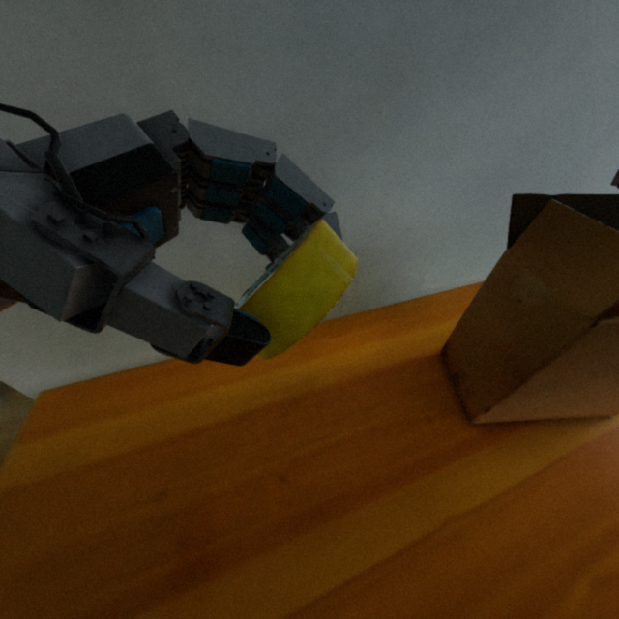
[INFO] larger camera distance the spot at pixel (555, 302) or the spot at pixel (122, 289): The spot at pixel (555, 302).
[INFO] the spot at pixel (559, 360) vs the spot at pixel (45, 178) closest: The spot at pixel (45, 178).
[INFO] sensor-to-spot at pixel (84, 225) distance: 8.5 cm.
